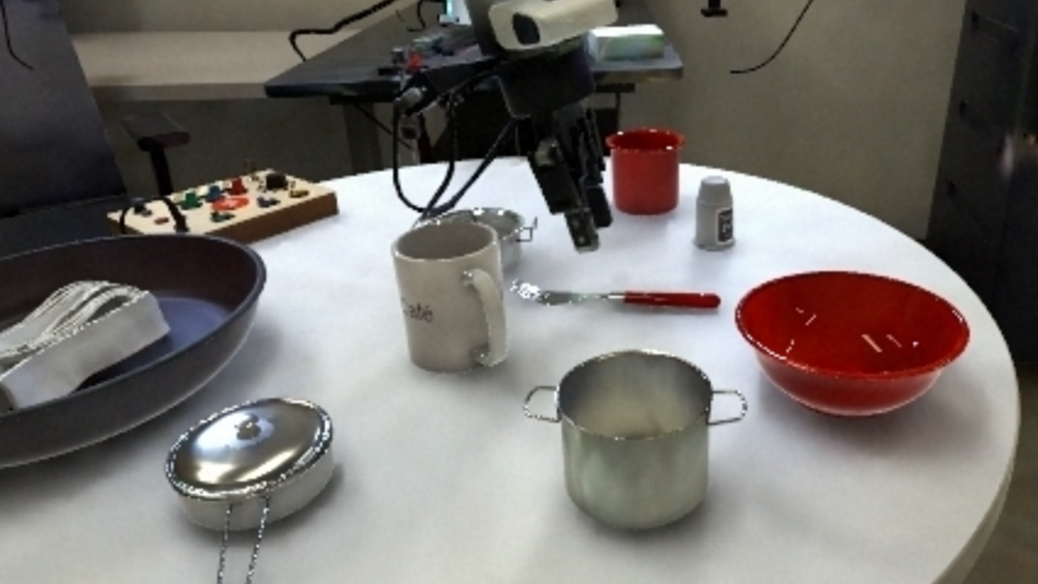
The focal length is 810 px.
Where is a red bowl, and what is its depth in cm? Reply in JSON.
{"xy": [824, 350], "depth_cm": 63.9}
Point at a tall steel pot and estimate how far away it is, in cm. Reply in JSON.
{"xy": [653, 455], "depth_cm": 44.9}
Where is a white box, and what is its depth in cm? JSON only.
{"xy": [616, 40], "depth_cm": 121.1}
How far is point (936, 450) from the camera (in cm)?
53.1
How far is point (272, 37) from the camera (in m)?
2.254
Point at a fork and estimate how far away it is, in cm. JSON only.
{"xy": [616, 296], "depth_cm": 73.0}
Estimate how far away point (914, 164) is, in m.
2.370
